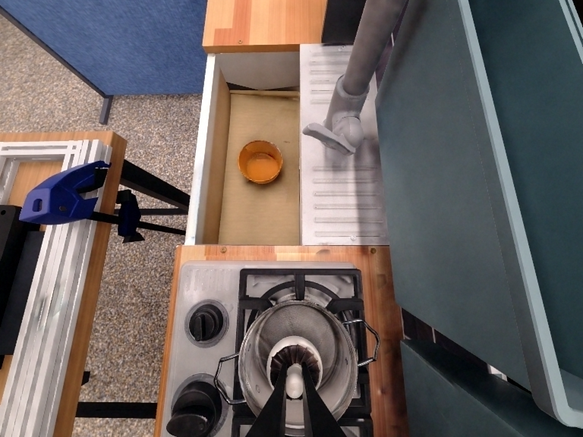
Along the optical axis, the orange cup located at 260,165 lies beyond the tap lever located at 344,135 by 0.16 m.
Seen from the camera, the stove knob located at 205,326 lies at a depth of 0.19 m.
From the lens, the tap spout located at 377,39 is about 0.13 m away.
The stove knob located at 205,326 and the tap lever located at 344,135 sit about 0.25 m from each other.
